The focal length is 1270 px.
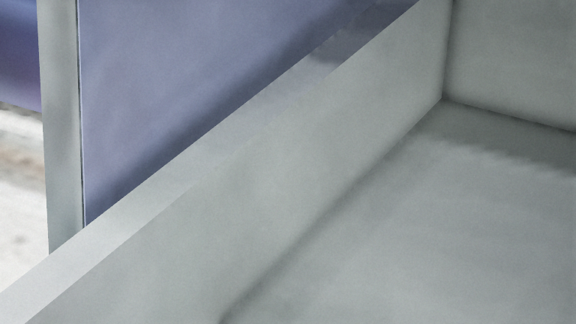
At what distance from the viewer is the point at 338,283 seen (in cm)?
56.5

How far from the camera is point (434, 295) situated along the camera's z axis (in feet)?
1.84

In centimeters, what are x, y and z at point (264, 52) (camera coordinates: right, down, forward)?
(-1.1, -5.1, 59.5)

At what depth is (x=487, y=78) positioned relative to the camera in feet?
2.35

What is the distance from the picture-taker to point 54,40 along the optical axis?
0.45m

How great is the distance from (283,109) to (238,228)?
0.06 m

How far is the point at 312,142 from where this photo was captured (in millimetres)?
575

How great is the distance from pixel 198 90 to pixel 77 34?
103mm

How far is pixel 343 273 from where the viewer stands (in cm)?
57.2

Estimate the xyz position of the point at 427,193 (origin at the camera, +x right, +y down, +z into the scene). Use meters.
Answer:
(0.070, 0.016, 0.639)

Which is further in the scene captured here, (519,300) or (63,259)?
(519,300)

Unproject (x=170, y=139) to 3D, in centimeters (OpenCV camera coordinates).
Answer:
(-4.9, -1.0, 53.1)

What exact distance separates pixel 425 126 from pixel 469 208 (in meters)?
0.09

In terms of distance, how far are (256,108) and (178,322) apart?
0.324 feet

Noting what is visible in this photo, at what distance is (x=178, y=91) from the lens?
20.75 inches

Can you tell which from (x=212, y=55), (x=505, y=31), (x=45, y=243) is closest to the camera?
(x=212, y=55)

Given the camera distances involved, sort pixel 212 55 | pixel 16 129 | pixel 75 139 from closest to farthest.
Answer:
pixel 75 139 → pixel 212 55 → pixel 16 129

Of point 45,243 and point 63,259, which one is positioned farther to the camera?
point 45,243

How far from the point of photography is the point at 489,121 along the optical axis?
0.71m

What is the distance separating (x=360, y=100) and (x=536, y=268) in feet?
0.38

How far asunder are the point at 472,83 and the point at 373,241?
163 mm

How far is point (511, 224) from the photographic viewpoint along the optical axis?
2.021 ft

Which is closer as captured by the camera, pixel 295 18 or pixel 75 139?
pixel 75 139
